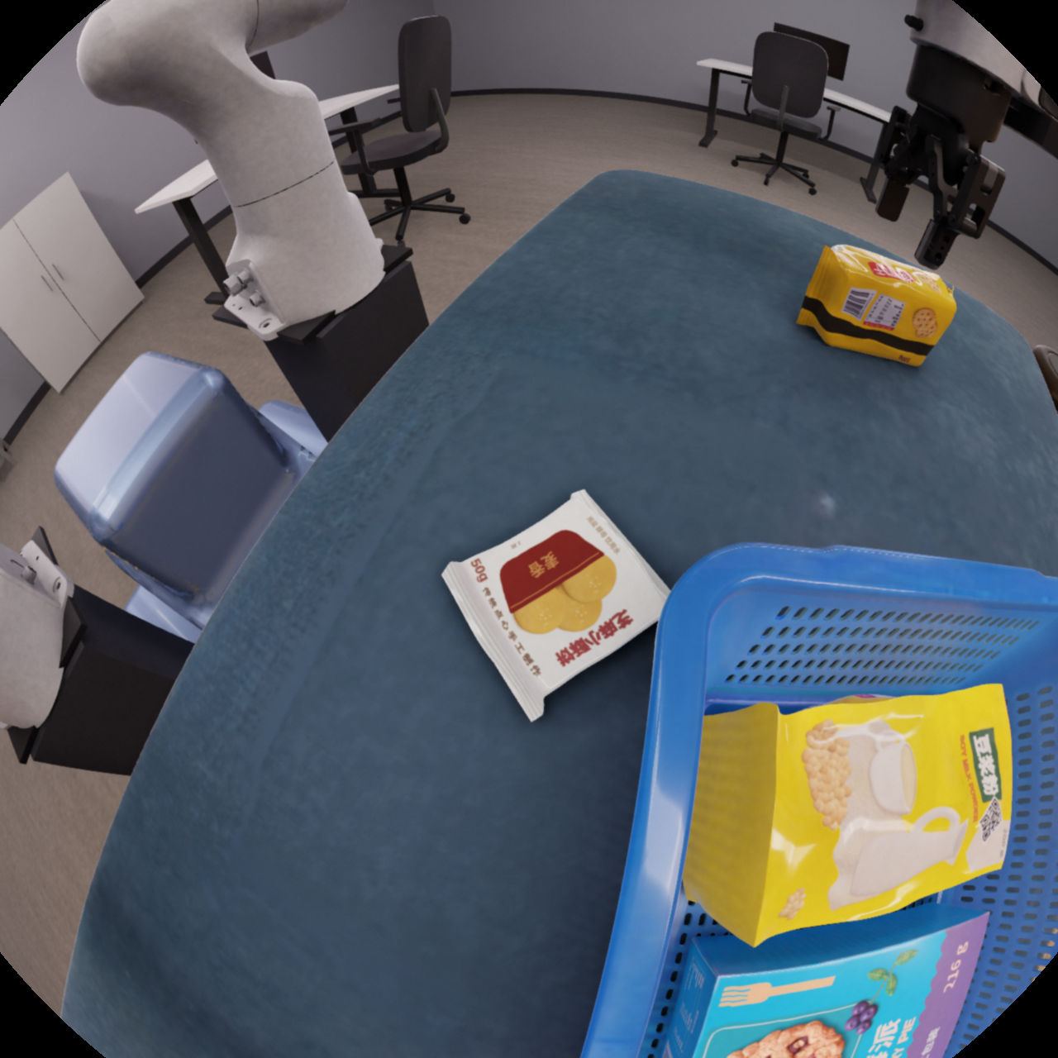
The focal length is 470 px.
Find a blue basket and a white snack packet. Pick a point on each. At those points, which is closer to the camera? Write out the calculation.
Blue basket: at (727, 601), depth ≈ 15.0 cm
White snack packet: at (593, 595), depth ≈ 22.7 cm
Compare the depths: 15.0 < 22.7
Closer: blue basket
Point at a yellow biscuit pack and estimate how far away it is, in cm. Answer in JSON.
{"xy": [905, 321], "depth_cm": 28.4}
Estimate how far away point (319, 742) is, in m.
0.226
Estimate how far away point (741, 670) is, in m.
0.200
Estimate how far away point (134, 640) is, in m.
0.367
